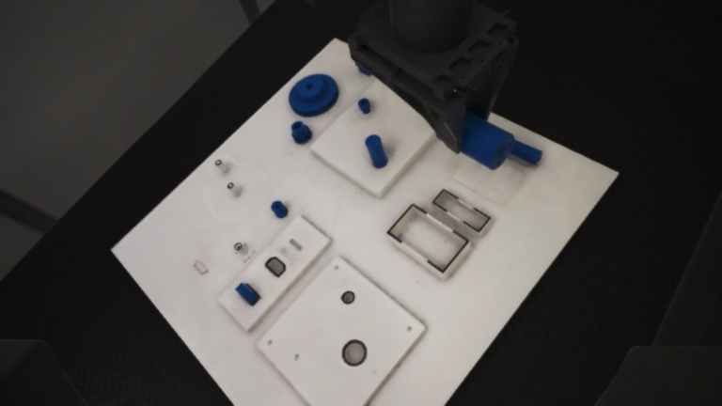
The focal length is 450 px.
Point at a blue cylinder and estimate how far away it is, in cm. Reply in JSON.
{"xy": [530, 155], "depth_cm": 43.0}
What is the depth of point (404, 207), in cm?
45.0
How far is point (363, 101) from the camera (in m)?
0.498
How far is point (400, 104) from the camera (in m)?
0.499
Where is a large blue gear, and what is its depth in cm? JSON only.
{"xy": [312, 100], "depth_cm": 53.4}
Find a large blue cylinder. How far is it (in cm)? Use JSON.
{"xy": [489, 154], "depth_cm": 35.9}
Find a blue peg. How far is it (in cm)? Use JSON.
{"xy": [378, 150], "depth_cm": 44.0}
